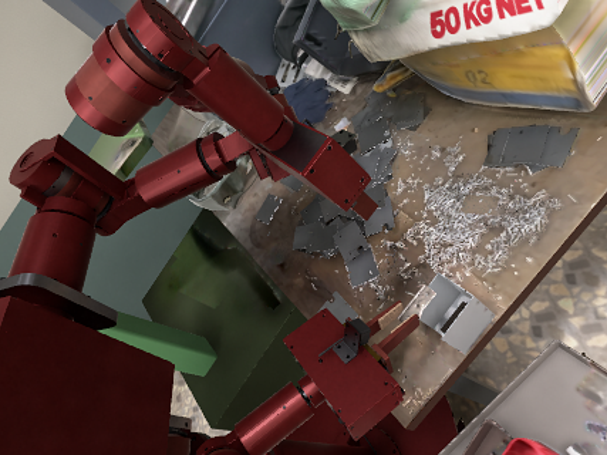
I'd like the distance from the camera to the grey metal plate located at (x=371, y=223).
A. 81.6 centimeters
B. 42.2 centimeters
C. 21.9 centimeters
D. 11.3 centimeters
A. 81.6 centimeters
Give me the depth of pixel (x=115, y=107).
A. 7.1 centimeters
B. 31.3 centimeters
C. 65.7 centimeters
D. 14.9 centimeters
B. 31.3 centimeters
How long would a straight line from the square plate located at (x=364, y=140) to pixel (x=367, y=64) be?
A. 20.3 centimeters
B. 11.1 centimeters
A. 20.3 centimeters
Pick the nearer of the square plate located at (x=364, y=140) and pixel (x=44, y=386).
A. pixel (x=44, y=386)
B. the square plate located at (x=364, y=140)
A. pixel (x=44, y=386)
